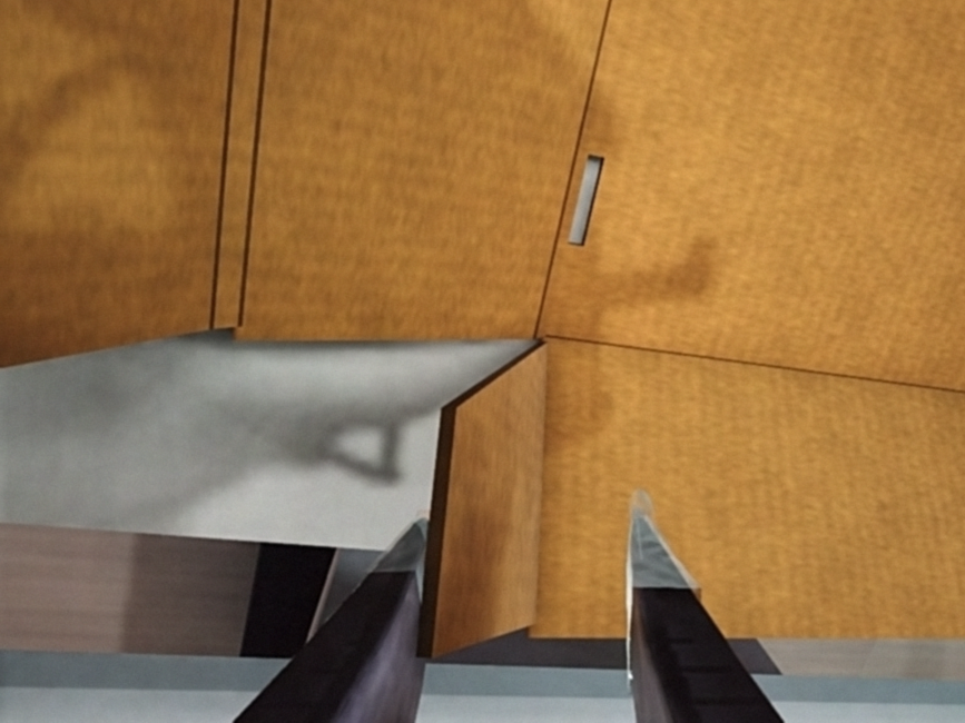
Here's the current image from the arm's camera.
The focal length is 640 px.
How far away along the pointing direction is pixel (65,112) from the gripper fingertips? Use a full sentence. The gripper's remaining advance to be level with pixel (65,112) is 2.7 centimeters.
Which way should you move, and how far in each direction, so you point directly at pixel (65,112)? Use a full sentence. For a straight-on approach to pixel (65,112), shift the end effector 7.4 centimeters to the left and 6.3 centimeters up.
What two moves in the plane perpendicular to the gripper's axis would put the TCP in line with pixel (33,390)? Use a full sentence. Move the gripper 12.9 centimeters to the left and 1.1 centimeters down.
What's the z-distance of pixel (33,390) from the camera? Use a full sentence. From where the picture was taken, pixel (33,390) is about 16.3 centimeters away.
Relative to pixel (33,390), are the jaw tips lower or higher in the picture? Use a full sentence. In the picture, the jaw tips appear lower than pixel (33,390).
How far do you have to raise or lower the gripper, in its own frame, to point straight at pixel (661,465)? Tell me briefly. Move the gripper 4.2 centimeters down.
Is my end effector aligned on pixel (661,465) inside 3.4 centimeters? No.
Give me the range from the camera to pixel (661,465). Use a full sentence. From the viewpoint of this photo, pixel (661,465) is 18.3 centimeters away.
